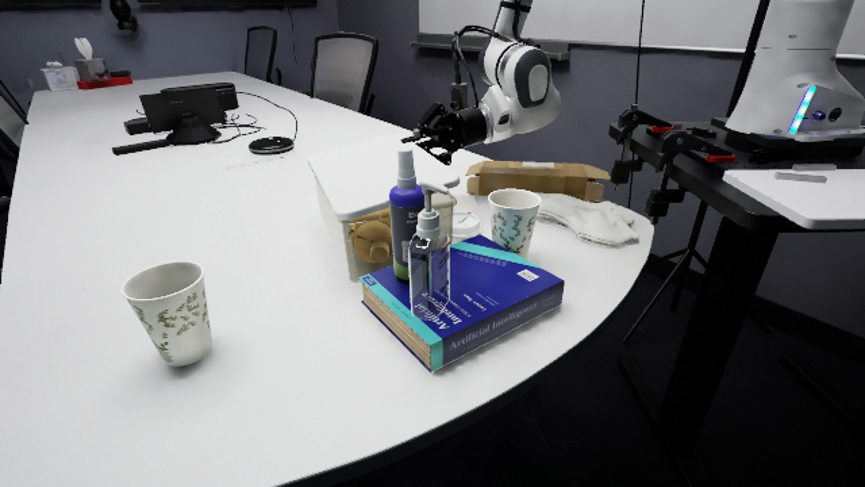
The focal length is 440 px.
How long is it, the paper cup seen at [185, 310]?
Around 0.127m.
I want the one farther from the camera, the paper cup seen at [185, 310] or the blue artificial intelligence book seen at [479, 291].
The blue artificial intelligence book.
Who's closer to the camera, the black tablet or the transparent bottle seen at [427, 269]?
The transparent bottle.
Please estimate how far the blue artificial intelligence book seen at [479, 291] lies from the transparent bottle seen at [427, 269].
Around 0.122m.
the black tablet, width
Around 0.235m.
